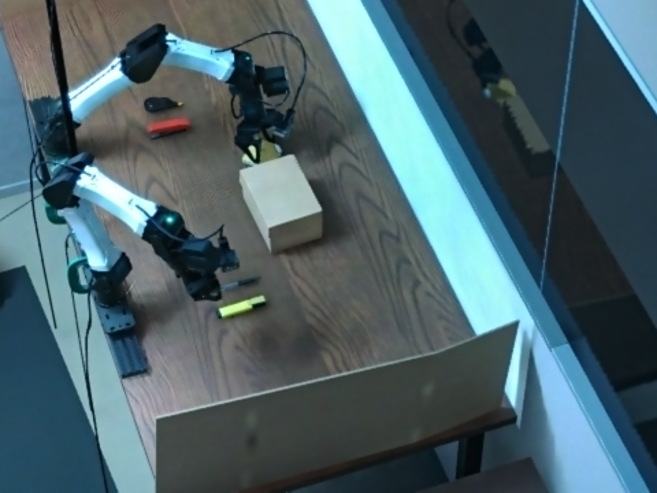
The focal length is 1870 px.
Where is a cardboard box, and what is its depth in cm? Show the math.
Location: (293, 212)
Endpoints: (263, 163), (302, 243)
Apparent span = √((302 − 263)² + (243 − 163)²) = 89 px
Physical span ≈ 22.0 cm
Depth = focal length × physical span / apparent span = 1870 × 22.0 / 89 = 462.2 cm
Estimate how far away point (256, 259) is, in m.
4.48
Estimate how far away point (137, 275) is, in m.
4.45
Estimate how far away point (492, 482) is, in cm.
405.9
